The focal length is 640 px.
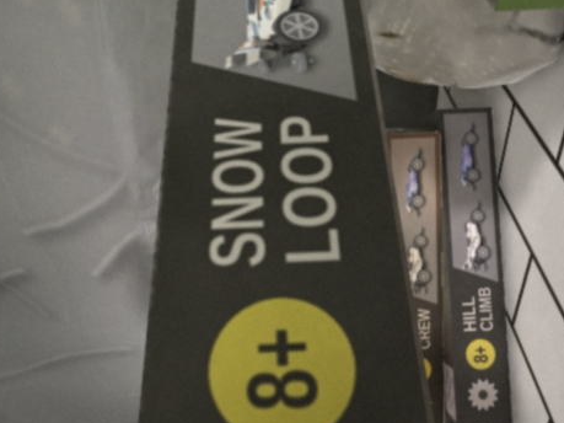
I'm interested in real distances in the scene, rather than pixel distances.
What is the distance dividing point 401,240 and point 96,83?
51.7cm

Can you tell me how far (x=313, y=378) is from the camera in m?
0.09

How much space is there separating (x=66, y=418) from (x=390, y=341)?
0.95 metres

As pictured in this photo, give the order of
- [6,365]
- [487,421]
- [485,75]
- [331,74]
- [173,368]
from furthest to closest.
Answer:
1. [6,365]
2. [487,421]
3. [485,75]
4. [331,74]
5. [173,368]

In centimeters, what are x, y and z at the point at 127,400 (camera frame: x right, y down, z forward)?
(-21.2, 25.9, 88.7)

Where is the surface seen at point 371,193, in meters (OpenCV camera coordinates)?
(0.015, -0.003, 0.105)

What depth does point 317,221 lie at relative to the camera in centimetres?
10.3

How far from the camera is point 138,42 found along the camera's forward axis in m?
0.56

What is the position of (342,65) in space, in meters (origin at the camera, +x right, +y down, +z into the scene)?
(0.012, -0.028, 0.122)

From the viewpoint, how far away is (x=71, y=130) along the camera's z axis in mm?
591

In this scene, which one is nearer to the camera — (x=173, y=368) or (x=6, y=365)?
(x=173, y=368)

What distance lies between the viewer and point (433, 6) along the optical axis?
40.9cm

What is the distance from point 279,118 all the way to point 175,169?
2.1cm

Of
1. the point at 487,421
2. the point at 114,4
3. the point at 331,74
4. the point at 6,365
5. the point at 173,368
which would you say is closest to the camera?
the point at 173,368

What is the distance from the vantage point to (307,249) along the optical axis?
0.10 metres

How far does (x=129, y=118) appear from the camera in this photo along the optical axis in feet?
1.91

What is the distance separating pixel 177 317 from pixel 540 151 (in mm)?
336

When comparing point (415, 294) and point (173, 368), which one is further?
point (415, 294)

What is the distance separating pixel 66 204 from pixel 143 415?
58.0 centimetres

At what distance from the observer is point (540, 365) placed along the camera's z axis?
397 millimetres

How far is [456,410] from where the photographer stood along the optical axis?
0.45 meters

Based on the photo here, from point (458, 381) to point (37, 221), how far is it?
442mm

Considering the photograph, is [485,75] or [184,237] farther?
[485,75]
